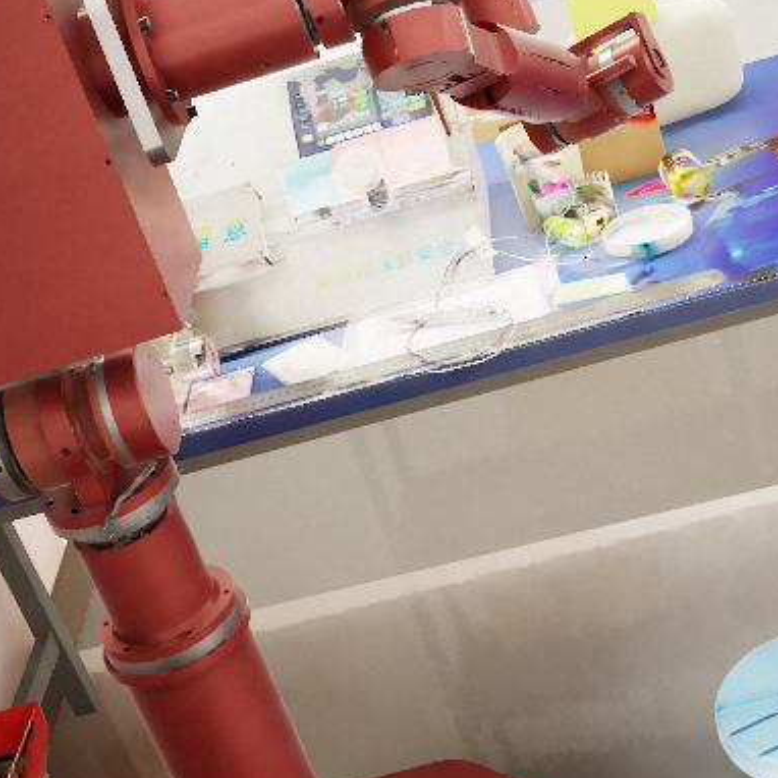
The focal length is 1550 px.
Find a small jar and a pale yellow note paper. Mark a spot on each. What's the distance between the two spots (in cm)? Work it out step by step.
Small jar: at (685, 176), depth ≈ 180.5 cm
Pale yellow note paper: at (601, 286), depth ≈ 168.6 cm
Offset across the image ≈ 17.5 cm
Depth offset = 180.5 − 168.6 = 11.9 cm
Straight-line distance = √(offset across the image² + depth offset²) = √(17.5² + 11.9²) = 21.2 cm
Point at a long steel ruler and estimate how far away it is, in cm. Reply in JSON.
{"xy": [703, 280], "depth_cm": 162.7}
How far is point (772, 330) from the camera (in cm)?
309.5
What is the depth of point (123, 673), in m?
1.431
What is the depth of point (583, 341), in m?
1.624
